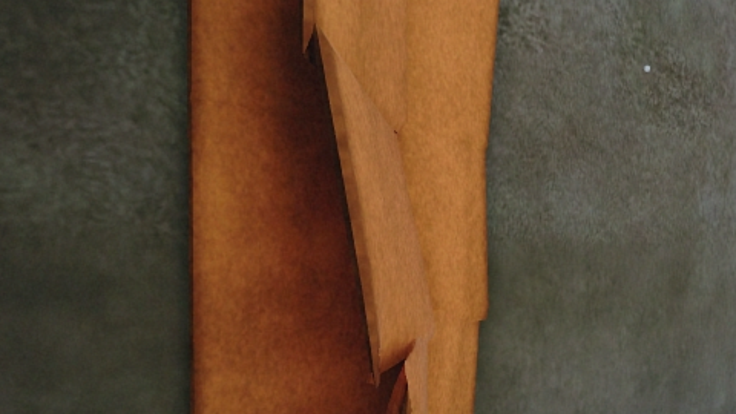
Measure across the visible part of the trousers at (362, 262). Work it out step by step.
Physical size ≈ 12.6 cm
Edge pixels: (188, 262), (487, 262)
Apparent size = 487 − 188 = 299 px
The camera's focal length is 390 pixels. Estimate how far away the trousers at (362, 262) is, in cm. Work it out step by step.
Distance = focal length × physical size / apparent size = 390 × 12.6 / 299 = 16.4 cm
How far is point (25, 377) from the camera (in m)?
0.114
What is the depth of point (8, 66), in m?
0.109
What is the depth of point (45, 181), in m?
0.114
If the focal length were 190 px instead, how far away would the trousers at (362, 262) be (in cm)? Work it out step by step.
Distance = focal length × physical size / apparent size = 190 × 12.6 / 299 = 8.0 cm
